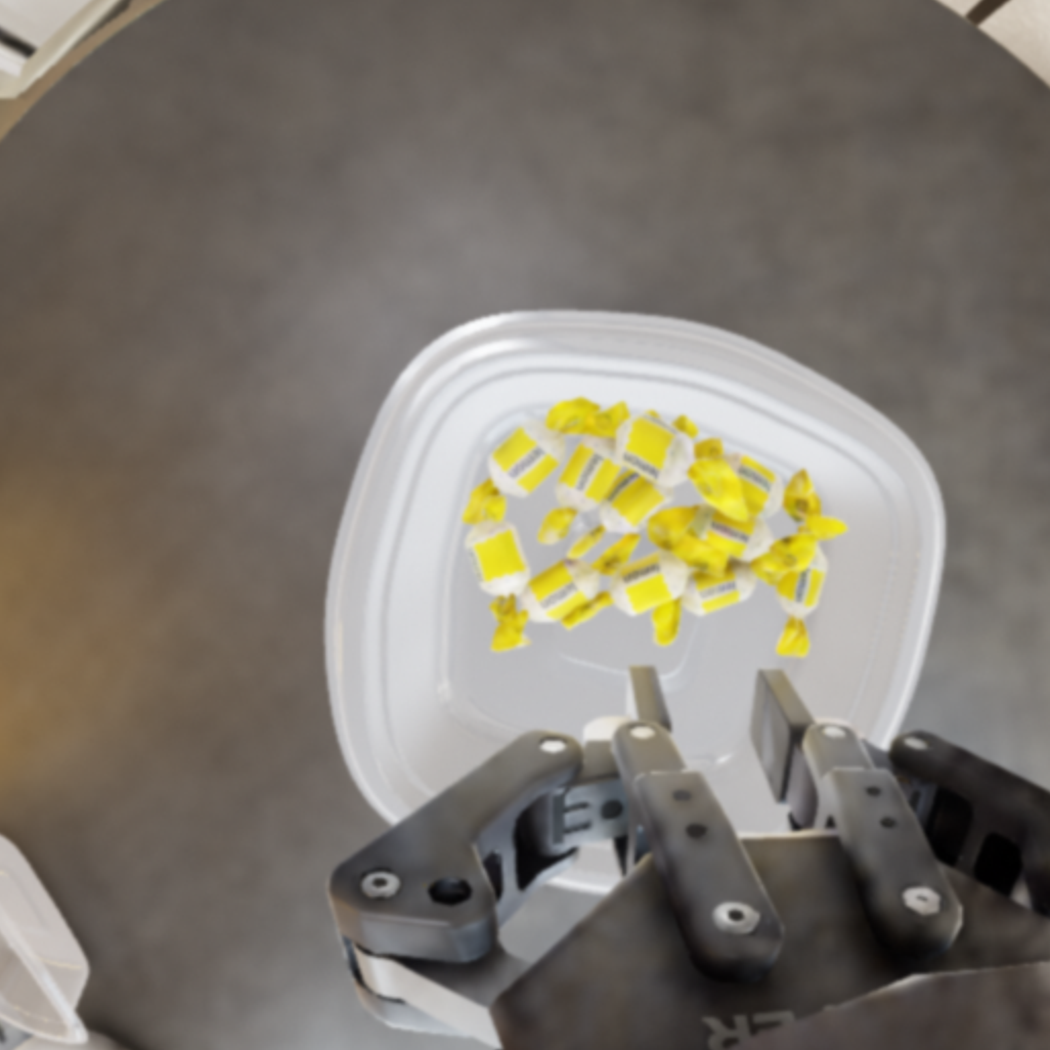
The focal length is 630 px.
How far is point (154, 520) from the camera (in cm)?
20.8
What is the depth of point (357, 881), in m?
0.075
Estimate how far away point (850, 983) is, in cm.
6.4
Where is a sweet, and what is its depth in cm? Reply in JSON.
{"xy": [741, 582], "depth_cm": 20.8}
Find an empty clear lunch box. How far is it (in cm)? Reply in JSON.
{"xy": [23, 954], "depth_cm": 21.0}
